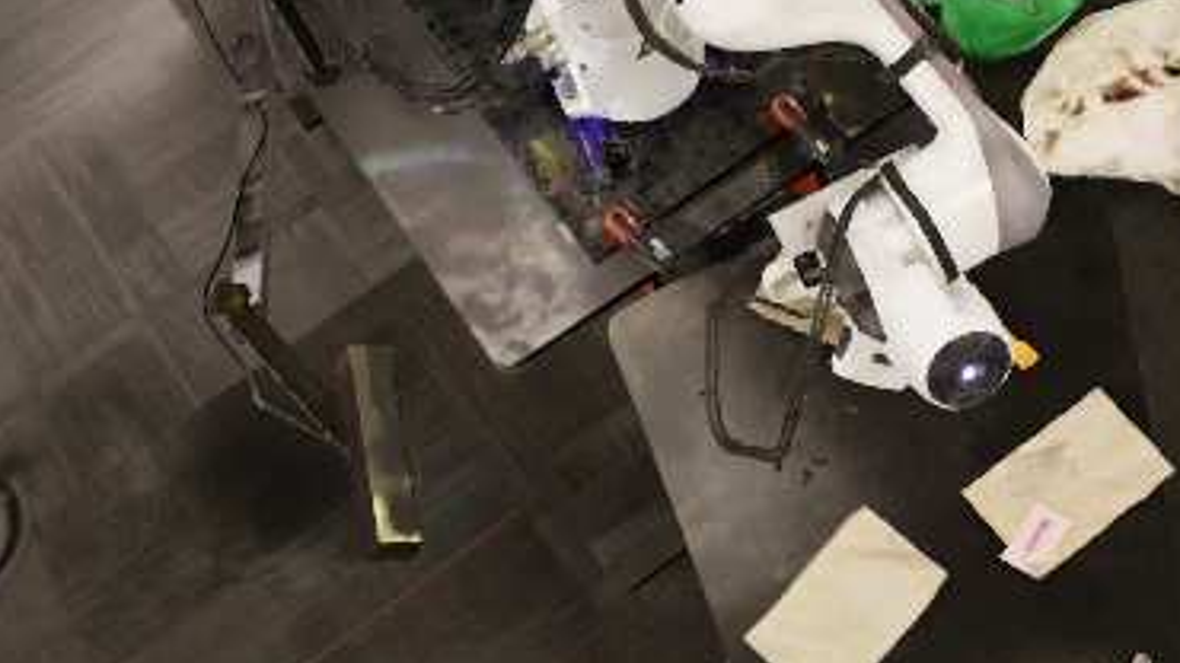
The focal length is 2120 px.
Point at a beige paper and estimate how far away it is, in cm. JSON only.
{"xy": [1089, 447], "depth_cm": 195.4}
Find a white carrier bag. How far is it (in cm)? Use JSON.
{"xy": [1162, 113], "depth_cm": 307.6}
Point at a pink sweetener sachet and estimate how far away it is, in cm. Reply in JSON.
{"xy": [1038, 546], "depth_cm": 191.0}
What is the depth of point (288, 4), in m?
2.252
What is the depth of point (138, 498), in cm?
316.3
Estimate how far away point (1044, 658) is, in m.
1.865
